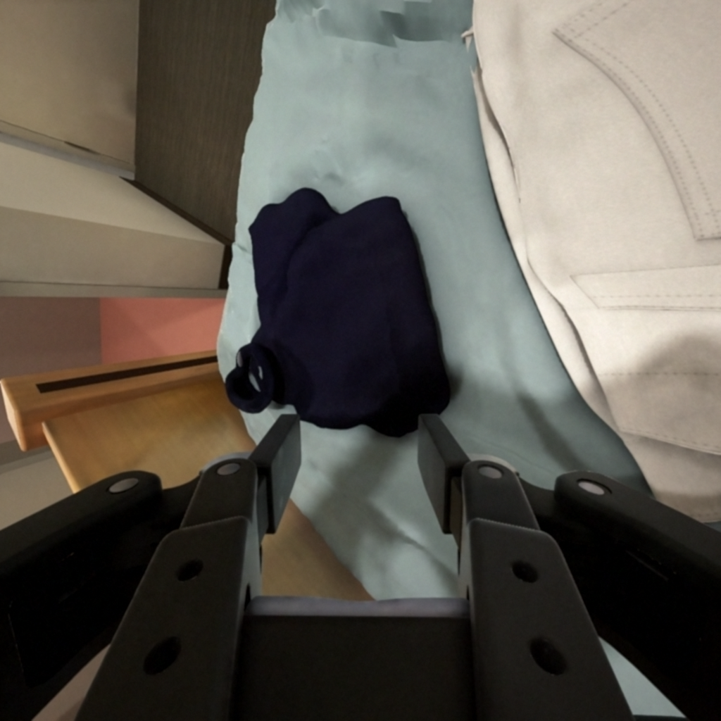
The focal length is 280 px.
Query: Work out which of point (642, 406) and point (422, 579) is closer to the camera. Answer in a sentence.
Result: Weighing point (642, 406) against point (422, 579) for camera distance, the nearer is point (642, 406).
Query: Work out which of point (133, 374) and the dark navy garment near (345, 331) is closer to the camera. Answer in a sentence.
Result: Weighing point (133, 374) against the dark navy garment near (345, 331) for camera distance, the nearer is the dark navy garment near (345, 331).
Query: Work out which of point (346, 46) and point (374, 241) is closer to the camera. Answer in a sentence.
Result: Weighing point (346, 46) against point (374, 241) for camera distance, the nearer is point (374, 241).
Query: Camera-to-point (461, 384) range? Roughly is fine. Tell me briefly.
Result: The camera depth at point (461, 384) is 22 cm.
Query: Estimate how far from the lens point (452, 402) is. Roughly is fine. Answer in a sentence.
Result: Relative to the camera, point (452, 402) sits at a depth of 22 cm.
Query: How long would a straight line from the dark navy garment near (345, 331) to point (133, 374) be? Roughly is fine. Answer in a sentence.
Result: The 3D distance between the dark navy garment near (345, 331) and point (133, 374) comes to 34 cm.
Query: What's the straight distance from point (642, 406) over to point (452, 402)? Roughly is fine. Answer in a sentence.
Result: A straight line from point (642, 406) to point (452, 402) would be 11 cm long.
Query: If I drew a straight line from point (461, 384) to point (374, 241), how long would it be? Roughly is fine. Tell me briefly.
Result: The distance from point (461, 384) to point (374, 241) is 13 cm.
